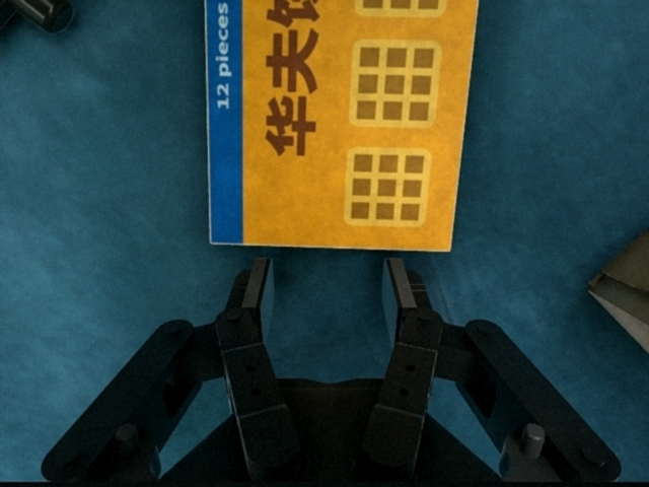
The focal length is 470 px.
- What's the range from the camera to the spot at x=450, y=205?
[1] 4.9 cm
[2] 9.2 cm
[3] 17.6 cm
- [3] 17.6 cm
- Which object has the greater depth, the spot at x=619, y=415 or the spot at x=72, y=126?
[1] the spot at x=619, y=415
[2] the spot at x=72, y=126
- [1] the spot at x=619, y=415
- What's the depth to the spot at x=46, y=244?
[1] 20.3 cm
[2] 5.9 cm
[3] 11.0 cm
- [1] 20.3 cm
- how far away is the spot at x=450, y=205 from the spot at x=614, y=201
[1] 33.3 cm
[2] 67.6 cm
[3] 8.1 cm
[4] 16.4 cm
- [3] 8.1 cm
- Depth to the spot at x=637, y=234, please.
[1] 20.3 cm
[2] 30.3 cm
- [1] 20.3 cm
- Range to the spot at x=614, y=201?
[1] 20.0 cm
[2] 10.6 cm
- [1] 20.0 cm
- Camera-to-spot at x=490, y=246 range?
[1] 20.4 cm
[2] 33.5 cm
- [1] 20.4 cm
